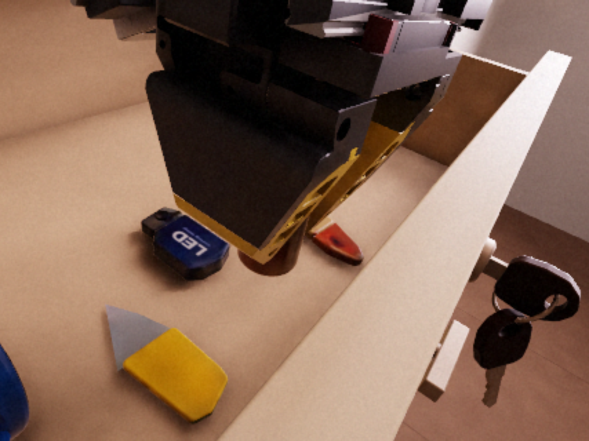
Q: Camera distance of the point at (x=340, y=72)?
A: ~8.1cm.
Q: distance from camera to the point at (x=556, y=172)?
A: ~142.6cm.
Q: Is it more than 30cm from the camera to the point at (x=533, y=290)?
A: No.
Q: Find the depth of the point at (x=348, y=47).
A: ~7.8cm.
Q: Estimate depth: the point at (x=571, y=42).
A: ~124.4cm.
